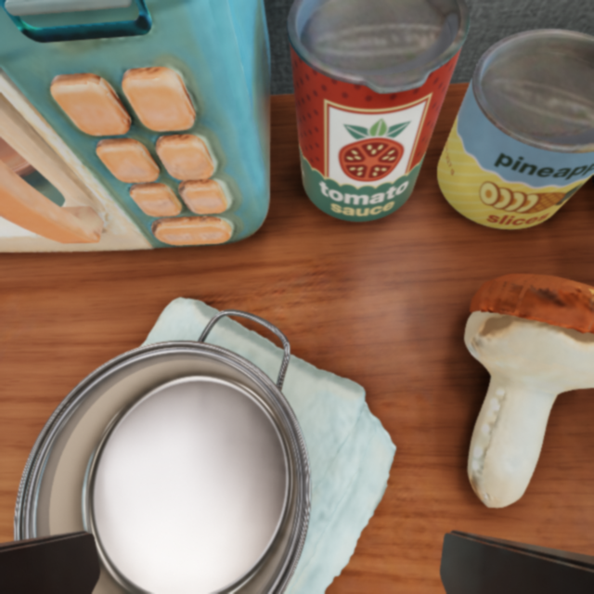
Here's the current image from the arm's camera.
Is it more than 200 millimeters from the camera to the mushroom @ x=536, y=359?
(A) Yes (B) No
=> (B) No
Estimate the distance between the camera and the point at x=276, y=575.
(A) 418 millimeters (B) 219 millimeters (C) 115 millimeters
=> (C) 115 millimeters
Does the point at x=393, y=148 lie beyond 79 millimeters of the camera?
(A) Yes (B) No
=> (A) Yes
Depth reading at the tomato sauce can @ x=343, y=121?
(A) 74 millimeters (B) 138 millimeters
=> (B) 138 millimeters
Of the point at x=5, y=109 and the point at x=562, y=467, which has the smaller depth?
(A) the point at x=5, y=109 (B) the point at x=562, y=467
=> (A) the point at x=5, y=109
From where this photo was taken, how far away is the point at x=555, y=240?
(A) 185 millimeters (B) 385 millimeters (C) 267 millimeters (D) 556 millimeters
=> (A) 185 millimeters
